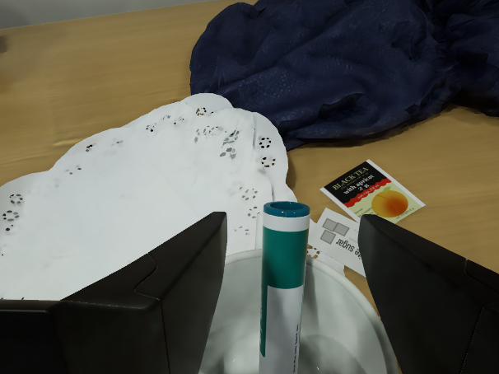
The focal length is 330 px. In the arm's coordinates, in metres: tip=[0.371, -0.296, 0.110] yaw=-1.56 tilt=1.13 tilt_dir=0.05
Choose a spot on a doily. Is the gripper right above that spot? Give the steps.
Doily: at (263, 123)
Going straight down, the gripper lands at: (294, 283)
Gap right in the picture ~ -0.018 m
Gap up in the picture ~ 0.175 m
Picture right, in the arm's axes = (cos(yaw), sin(yaw)) = (cos(-1.56), sin(-1.56)) = (0.011, -1.000)
Picture up, in the arm's axes = (-sin(yaw), cos(yaw)) = (1.000, 0.011)
Move = gap right * picture right + gap up * picture up = -0.018 * (0.011, -1.000) + 0.175 * (1.000, 0.011) = (0.175, 0.020) m
Target = tip + move = (0.371, -0.296) + (0.175, 0.020) = (0.546, -0.276) m
Distance to move = sqrt(0.175**2 + 0.020**2) = 0.176 m
Lined up (within 0.02 m)? 0.176 >= 0.02, so no
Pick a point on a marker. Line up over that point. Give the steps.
Marker: at (279, 254)
Going straight down, the gripper lands at: (294, 283)
Gap right in the picture ~ -0.005 m
Gap up in the picture ~ 0.007 m
Picture right, in the arm's axes = (cos(yaw), sin(yaw)) = (cos(-1.56), sin(-1.56)) = (0.011, -1.000)
Picture up, in the arm's axes = (-sin(yaw), cos(yaw)) = (1.000, 0.011)
Move = gap right * picture right + gap up * picture up = -0.005 * (0.011, -1.000) + 0.007 * (1.000, 0.011) = (0.007, 0.005) m
Target = tip + move = (0.371, -0.296) + (0.007, 0.005) = (0.378, -0.291) m
Distance to move = sqrt(0.007**2 + 0.005**2) = 0.009 m
Lined up before the move (within 0.02 m)? 0.009 < 0.02, so yes
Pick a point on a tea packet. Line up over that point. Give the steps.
Tea packet: at (356, 194)
Going straight down, the gripper lands at: (294, 283)
Gap right in the picture ~ 0.058 m
Gap up in the picture ~ 0.122 m
Picture right, in the arm's axes = (cos(yaw), sin(yaw)) = (cos(-1.56), sin(-1.56)) = (0.011, -1.000)
Picture up, in the arm's axes = (-sin(yaw), cos(yaw)) = (1.000, 0.011)
Move = gap right * picture right + gap up * picture up = 0.058 * (0.011, -1.000) + 0.122 * (1.000, 0.011) = (0.123, -0.057) m
Target = tip + move = (0.371, -0.296) + (0.123, -0.057) = (0.494, -0.353) m
Distance to move = sqrt(0.123**2 + (-0.057)**2) = 0.136 m
Lined up before the move (within 0.02 m)? 0.136 >= 0.02, so no
